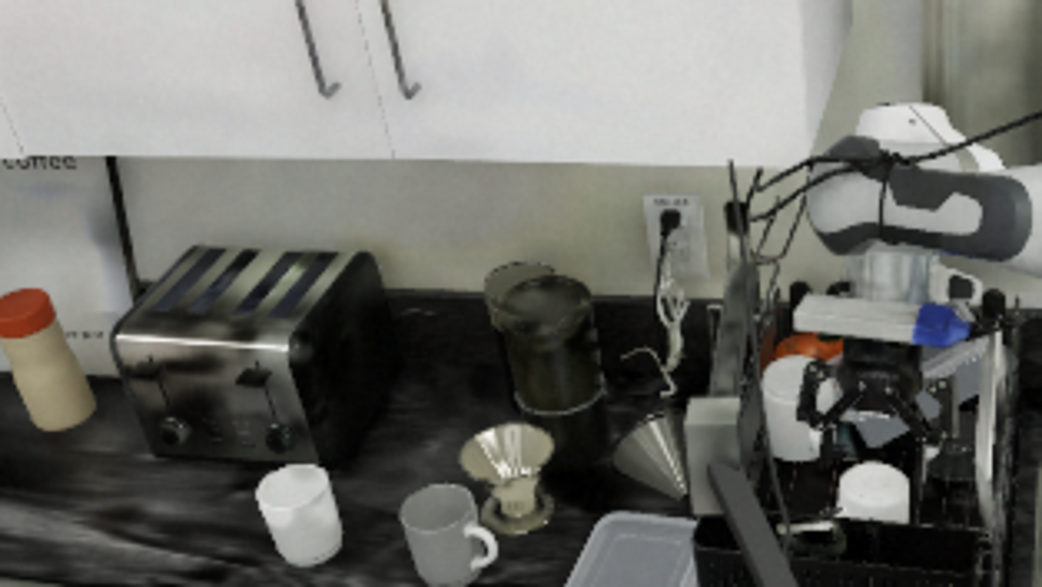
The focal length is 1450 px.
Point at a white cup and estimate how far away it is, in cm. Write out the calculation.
Position in the image: (306, 525)
Edge pixels: (286, 468), (317, 563)
Apparent span = √((317 − 286)² + (563 − 468)²) = 100 px
Actual span ≈ 11.4 cm
Distance from the camera = focal length × actual span ÷ apparent span = 1450 × 11.4 ÷ 100 = 165.3 cm
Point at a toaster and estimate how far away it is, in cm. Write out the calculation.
Position in the image: (194, 383)
Edge pixels: (109, 352), (404, 361)
Apparent span = √((404 − 109)² + (361 − 352)²) = 295 px
Actual span ≈ 35.9 cm
Distance from the camera = focal length × actual span ÷ apparent span = 1450 × 35.9 ÷ 295 = 176.5 cm
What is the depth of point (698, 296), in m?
1.799
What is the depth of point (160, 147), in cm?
142.1
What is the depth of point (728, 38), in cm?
123.1
